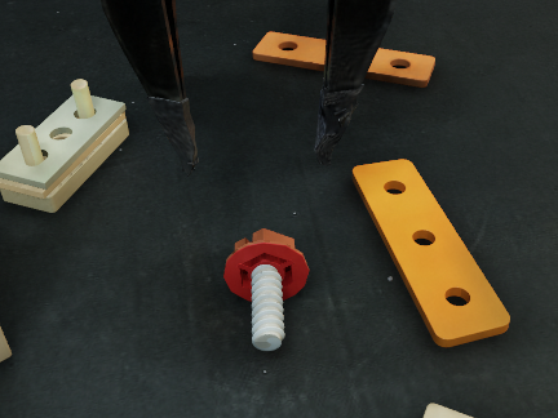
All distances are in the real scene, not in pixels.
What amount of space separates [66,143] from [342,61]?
16.6cm

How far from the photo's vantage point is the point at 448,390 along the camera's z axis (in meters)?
0.268

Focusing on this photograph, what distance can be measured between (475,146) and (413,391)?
15.8 centimetres

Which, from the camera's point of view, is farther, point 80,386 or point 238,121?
point 238,121

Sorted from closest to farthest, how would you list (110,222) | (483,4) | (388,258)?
(388,258)
(110,222)
(483,4)

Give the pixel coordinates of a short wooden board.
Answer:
[27, 191]

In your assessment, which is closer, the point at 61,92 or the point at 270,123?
the point at 270,123

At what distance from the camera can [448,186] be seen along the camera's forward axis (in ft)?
1.165

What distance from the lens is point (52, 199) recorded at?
34.2cm

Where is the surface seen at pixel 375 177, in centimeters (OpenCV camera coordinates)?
(4.7, -1.5, 35.2)

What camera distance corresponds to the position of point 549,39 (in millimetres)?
463

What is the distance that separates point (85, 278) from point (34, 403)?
62 millimetres

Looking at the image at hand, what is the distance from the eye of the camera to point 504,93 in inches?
16.39

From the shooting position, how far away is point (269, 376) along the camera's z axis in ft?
0.903

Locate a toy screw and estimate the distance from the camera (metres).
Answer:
[269, 283], 0.280 metres

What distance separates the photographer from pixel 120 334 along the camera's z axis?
0.292 metres

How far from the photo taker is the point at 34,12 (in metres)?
0.507

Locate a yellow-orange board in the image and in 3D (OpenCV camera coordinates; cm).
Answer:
(395, 213), at (5.3, 0.2, 33.2)

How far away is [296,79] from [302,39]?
39 millimetres

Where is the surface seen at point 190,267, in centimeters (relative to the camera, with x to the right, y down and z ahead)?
(-3.8, 2.5, 31.9)
